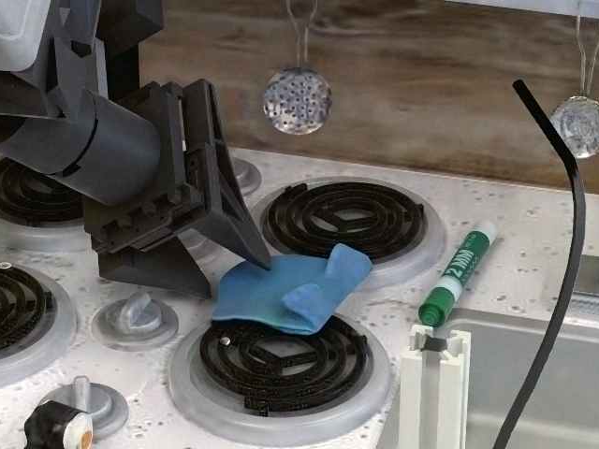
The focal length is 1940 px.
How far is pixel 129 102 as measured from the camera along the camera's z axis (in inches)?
46.92

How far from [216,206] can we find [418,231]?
191mm

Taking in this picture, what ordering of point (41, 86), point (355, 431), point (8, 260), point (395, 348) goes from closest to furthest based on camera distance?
point (41, 86) < point (355, 431) < point (395, 348) < point (8, 260)

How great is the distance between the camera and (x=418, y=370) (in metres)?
0.637

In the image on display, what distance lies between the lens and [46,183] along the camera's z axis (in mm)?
1353

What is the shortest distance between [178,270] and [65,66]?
216mm

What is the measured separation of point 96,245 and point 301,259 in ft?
0.461

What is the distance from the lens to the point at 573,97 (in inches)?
50.41

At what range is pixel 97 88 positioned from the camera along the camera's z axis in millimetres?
1166

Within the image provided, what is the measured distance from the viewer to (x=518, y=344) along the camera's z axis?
1215mm

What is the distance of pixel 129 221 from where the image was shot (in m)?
1.162

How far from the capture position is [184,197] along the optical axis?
1141 millimetres

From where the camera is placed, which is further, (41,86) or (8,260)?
(8,260)

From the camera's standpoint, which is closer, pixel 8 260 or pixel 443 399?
pixel 443 399

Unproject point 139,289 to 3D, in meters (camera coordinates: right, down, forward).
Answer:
(-0.103, 0.042, 1.254)

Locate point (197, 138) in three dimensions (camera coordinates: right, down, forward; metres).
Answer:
(-0.062, -0.052, 1.178)

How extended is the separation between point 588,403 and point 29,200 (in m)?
0.398
